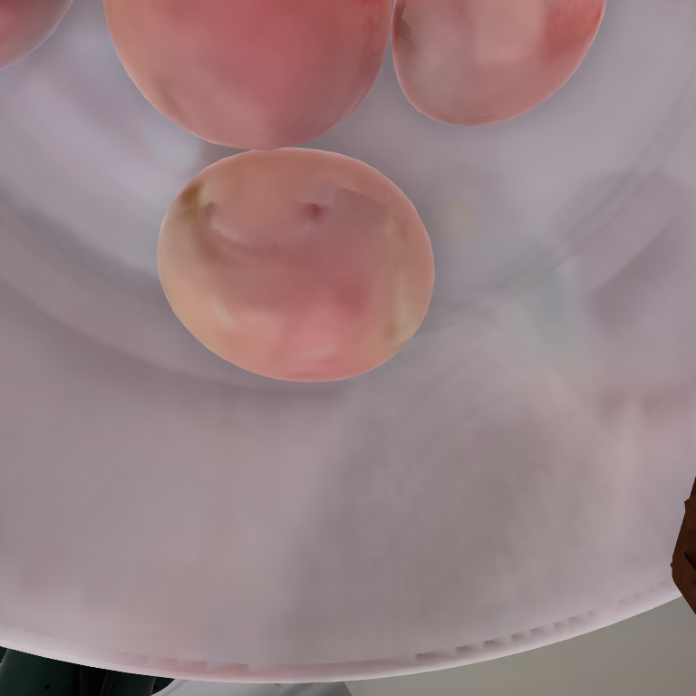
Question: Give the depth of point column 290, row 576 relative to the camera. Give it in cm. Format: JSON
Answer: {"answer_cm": 11.5}

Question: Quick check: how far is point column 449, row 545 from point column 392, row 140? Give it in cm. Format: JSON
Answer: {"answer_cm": 7.8}

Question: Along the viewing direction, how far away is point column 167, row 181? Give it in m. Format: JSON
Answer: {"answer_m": 0.142}

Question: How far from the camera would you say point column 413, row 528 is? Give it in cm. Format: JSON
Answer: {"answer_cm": 12.0}

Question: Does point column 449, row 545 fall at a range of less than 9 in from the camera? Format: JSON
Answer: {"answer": true}

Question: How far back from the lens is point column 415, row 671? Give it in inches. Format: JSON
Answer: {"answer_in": 4.1}

